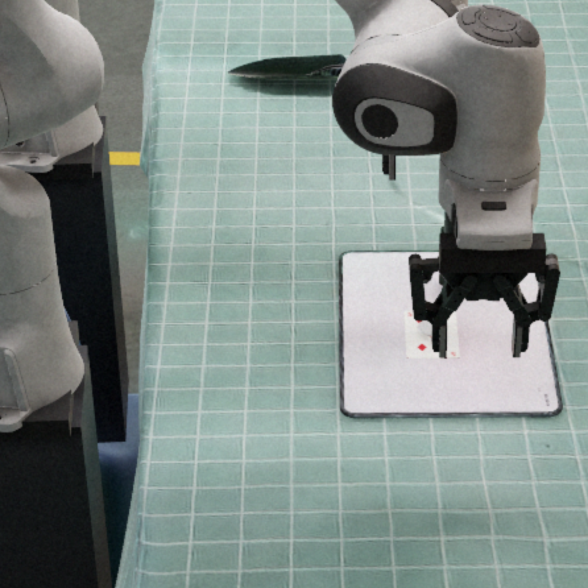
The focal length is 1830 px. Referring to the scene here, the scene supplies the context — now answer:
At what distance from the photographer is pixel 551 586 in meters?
1.670

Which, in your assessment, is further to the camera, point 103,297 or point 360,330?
point 103,297

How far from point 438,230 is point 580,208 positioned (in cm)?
17.8

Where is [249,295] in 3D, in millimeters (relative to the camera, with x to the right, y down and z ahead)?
(-49, 2, 2053)

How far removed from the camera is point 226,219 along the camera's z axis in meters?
2.182

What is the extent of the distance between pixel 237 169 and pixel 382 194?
7.42 inches

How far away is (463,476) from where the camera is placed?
70.71 inches

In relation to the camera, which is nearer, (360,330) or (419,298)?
(419,298)

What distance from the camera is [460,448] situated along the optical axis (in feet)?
6.005

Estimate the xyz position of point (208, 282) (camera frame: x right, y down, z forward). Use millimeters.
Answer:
(-96, -13, 2075)

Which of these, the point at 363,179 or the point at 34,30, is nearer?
the point at 34,30

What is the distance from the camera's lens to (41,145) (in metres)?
2.257

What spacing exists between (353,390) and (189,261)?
31.0 cm

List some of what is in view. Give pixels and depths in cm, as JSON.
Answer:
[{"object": "black garden trowel", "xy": [298, 71], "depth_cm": 247.0}]

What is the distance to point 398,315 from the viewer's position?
200.9 cm

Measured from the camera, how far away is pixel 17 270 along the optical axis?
1783 mm

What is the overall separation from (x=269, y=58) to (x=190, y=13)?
20.4cm

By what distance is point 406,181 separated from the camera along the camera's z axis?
2246 millimetres
